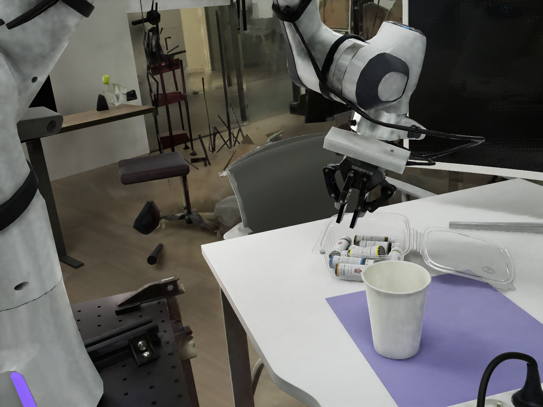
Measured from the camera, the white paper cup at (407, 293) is 68cm away.
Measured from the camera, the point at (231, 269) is 103cm away.
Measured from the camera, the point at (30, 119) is 72cm away.
